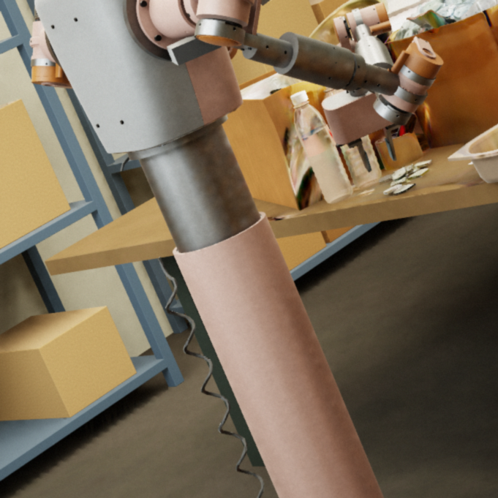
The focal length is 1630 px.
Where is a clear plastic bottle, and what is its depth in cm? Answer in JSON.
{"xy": [333, 174], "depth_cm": 321.3}
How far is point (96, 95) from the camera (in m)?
2.749
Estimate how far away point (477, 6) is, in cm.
313.9
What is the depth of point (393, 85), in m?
2.604
